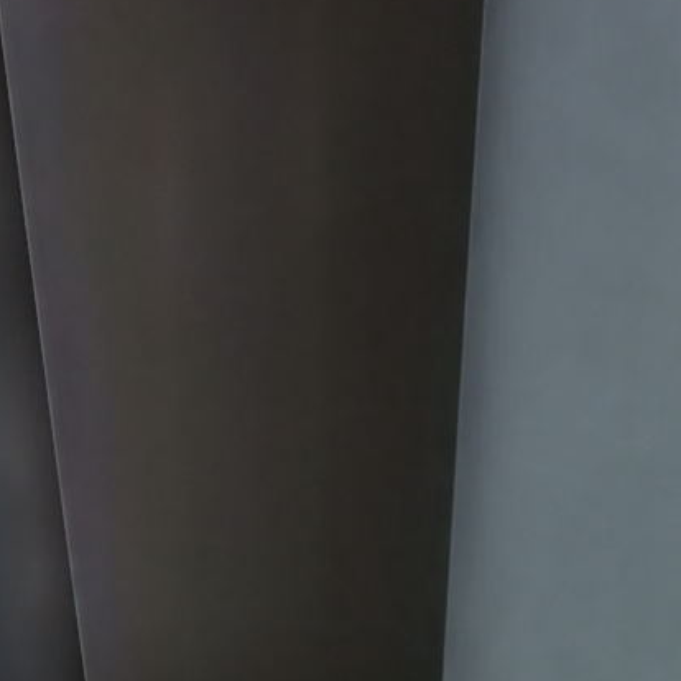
The camera is separated from point x=180, y=334 by 6.4 cm.
The camera is separated from point x=678, y=365 by 8.7 cm.
The image puts point x=522, y=152 at a depth of 7.8 cm.
The segment joining point x=599, y=138 and point x=522, y=152 has a length of 0.5 cm.
Measured from the camera, point x=599, y=138 is 7.8 cm away.
Going straight from point x=642, y=285 to point x=180, y=334 covers 3.7 cm.
